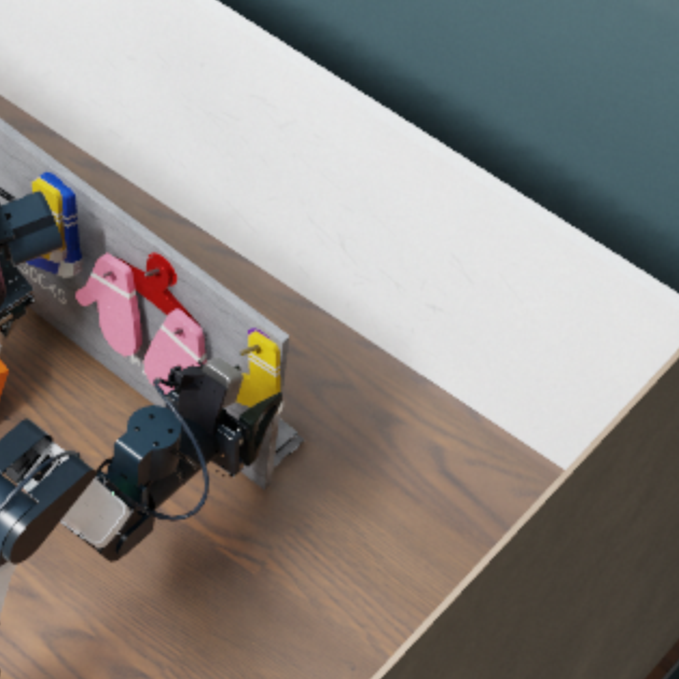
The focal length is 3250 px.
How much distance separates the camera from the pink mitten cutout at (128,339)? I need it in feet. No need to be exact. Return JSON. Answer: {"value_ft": 12}
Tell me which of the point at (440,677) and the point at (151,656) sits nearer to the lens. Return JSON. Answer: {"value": "point at (440,677)"}
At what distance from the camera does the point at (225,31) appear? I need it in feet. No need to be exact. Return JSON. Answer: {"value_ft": 12}
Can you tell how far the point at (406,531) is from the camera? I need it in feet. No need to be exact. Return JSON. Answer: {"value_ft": 12}
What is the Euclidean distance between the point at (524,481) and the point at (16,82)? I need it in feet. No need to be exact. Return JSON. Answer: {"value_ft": 3}
